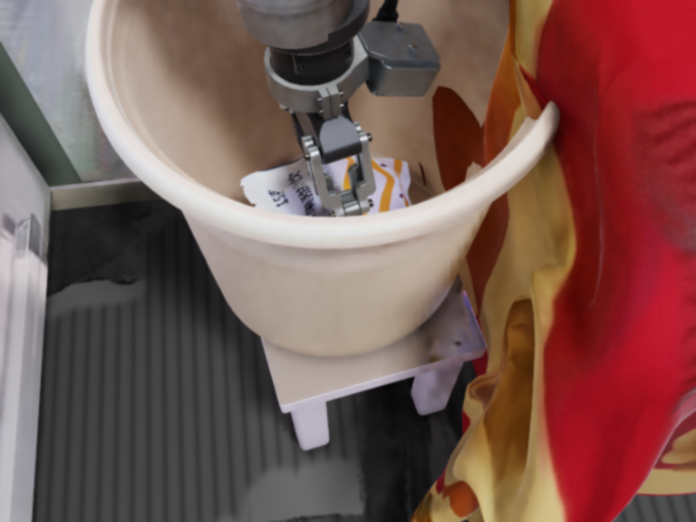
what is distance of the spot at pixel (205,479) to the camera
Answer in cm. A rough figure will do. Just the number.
76
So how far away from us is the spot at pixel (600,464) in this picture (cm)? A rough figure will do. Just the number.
35
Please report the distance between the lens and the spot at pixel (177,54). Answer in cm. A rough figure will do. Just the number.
52
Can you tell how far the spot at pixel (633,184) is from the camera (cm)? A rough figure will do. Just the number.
32
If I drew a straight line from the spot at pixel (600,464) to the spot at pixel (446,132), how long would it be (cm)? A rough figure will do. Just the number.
32
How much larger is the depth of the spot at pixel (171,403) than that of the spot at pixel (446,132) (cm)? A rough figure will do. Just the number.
19
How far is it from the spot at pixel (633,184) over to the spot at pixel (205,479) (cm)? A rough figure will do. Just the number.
57
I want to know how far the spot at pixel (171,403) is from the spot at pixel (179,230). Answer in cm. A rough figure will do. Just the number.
20
